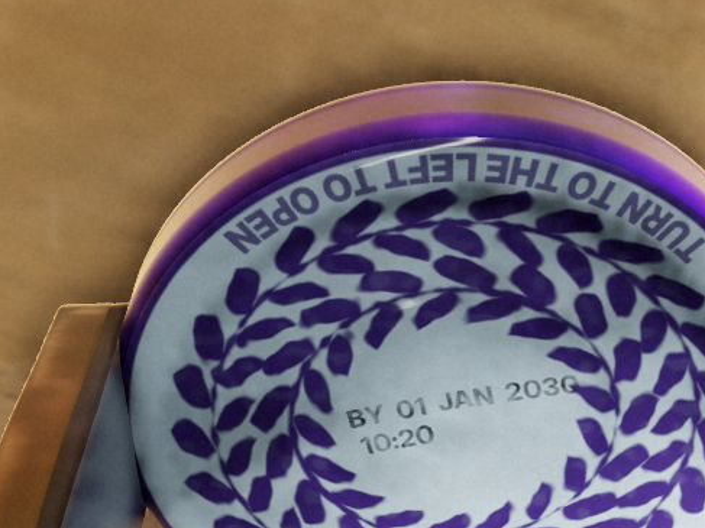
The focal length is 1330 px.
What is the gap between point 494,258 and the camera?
0.117 meters

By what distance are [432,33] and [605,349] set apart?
3.3 cm

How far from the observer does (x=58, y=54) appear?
12.3cm

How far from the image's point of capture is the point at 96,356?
0.121 meters

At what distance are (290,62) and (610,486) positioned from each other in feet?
0.172

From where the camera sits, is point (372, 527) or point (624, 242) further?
point (372, 527)

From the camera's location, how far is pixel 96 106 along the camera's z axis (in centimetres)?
12.6

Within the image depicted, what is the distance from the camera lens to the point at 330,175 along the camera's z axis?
0.112 metres

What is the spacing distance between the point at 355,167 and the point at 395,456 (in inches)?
1.33

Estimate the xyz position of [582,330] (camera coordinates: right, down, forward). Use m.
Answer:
(0.021, 0.006, 0.122)

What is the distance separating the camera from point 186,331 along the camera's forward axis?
12.1 cm

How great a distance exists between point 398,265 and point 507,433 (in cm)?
2.3

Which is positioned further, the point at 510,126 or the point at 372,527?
the point at 372,527

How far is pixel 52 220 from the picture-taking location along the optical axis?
132mm

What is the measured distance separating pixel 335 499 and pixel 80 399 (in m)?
0.031

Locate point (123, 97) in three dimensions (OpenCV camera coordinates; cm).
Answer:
(-2.1, -1.6, 12.5)

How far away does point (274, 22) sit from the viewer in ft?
0.397

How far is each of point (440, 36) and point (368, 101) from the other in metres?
0.011

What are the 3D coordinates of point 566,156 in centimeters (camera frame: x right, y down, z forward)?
(1.8, -0.9, 11.0)

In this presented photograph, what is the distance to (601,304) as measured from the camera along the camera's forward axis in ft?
0.392
